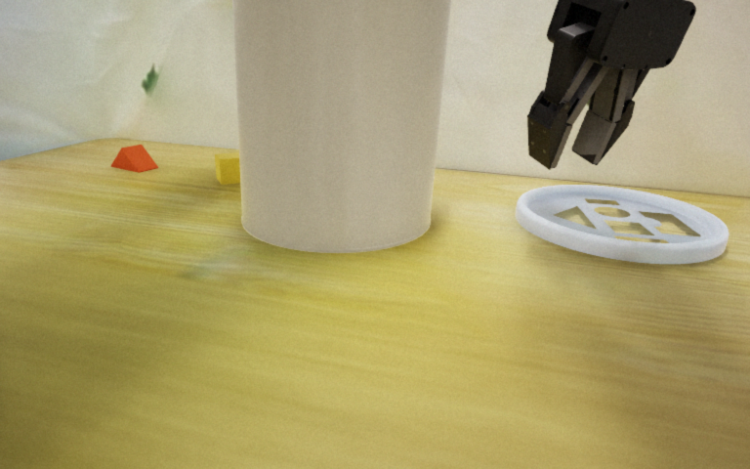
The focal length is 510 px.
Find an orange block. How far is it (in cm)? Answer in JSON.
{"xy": [131, 162], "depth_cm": 64.7}
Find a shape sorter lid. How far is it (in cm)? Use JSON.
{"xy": [684, 251], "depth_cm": 41.7}
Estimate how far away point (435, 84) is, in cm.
42.2
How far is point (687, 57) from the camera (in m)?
0.601
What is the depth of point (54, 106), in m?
0.747
